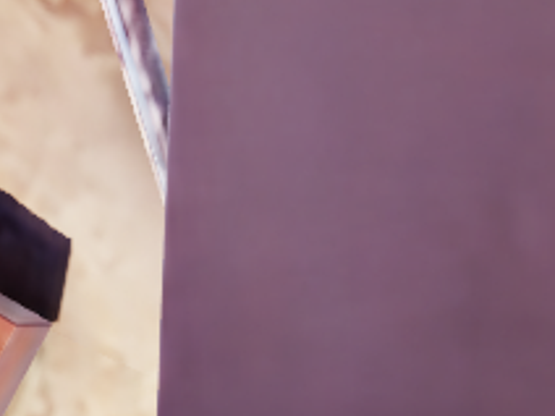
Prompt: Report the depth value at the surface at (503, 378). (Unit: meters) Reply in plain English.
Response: Looking through the camera, the surface at (503, 378) is about 0.087 m away.

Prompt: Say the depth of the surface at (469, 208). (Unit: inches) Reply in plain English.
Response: The range from the camera to the surface at (469, 208) is 3.4 in.

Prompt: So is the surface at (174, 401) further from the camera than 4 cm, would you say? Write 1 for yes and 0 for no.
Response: 1

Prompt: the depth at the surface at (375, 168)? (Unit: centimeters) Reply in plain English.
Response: The estimated depth of the surface at (375, 168) from the camera is 8.9 cm.

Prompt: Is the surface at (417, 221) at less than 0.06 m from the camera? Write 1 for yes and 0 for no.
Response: 0

